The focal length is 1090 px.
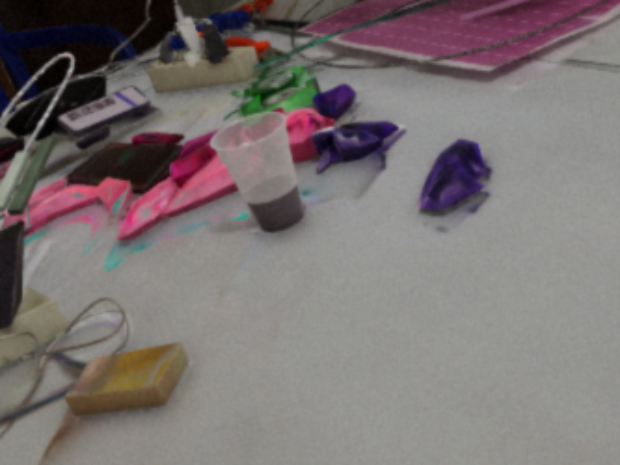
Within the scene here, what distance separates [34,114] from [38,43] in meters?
1.20

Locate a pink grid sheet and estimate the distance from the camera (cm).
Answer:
[436,23], 136.6 cm

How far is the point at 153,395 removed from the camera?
2.697 ft

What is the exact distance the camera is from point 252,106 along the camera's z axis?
1.30 meters

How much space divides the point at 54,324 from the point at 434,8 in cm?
70.6

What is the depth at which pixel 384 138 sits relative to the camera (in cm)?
113.3

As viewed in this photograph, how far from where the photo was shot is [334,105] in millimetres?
1218

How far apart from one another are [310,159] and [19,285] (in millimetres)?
330

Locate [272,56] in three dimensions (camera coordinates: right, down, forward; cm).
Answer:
(-4.9, -23.5, 146.1)

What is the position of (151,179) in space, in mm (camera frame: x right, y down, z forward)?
(-174, -58, 1212)

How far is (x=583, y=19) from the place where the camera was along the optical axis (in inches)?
48.69

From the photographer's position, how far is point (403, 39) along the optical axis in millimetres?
1345

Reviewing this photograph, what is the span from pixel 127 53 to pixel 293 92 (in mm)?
1189

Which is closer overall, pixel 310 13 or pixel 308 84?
pixel 308 84

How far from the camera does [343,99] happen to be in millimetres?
1229

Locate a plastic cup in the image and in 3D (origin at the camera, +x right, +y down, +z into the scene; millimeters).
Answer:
[252, 151], at (-51, -72, 973)

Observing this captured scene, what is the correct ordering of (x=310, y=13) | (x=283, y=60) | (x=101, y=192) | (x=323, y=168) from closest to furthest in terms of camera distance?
1. (x=323, y=168)
2. (x=101, y=192)
3. (x=283, y=60)
4. (x=310, y=13)

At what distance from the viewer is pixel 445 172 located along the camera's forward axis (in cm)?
98.5

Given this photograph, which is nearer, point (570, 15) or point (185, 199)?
point (185, 199)
